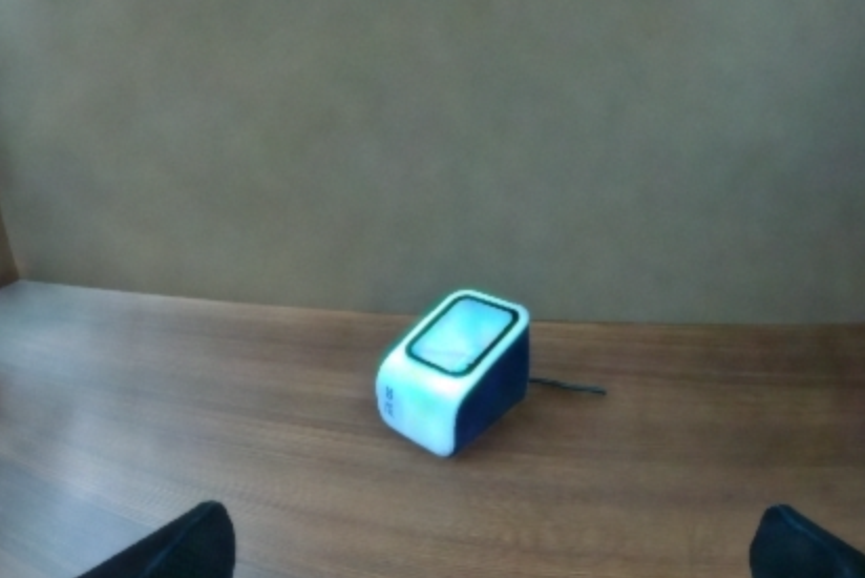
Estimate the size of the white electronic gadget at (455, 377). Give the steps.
Physical span: about 14.3 cm
Opposite edges: (401, 432), (524, 309)
Span in the image = sqrt((524 - 401)^2 + (432 - 309)^2) = 174 px
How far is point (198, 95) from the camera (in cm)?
61.8
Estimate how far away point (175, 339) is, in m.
0.604
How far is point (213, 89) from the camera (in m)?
0.613
